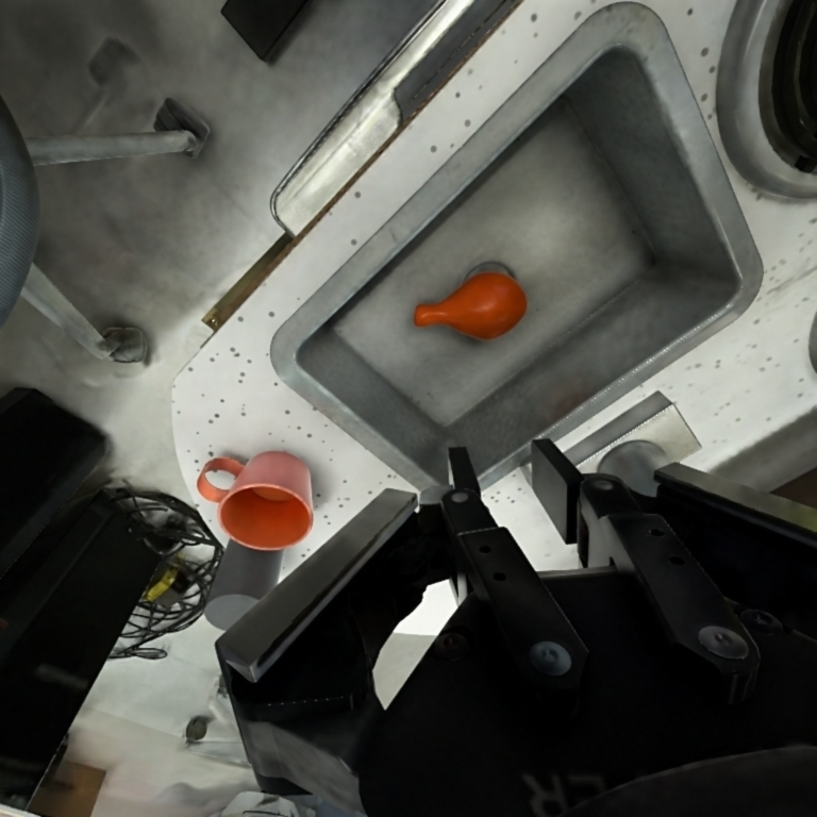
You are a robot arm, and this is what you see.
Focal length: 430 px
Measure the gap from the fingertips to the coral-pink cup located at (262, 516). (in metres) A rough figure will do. 0.20 m
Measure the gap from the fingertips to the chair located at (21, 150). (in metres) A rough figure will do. 0.40 m
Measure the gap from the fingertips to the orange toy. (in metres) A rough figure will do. 0.15 m
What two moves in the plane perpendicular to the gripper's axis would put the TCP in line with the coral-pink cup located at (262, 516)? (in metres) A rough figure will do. left 0.14 m; down 0.09 m
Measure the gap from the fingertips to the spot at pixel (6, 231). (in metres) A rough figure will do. 0.39 m
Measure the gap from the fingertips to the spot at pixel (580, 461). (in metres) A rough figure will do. 0.16 m
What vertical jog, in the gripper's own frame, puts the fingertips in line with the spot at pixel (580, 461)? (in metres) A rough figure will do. down 0.06 m
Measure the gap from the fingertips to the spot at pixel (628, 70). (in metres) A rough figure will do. 0.19 m
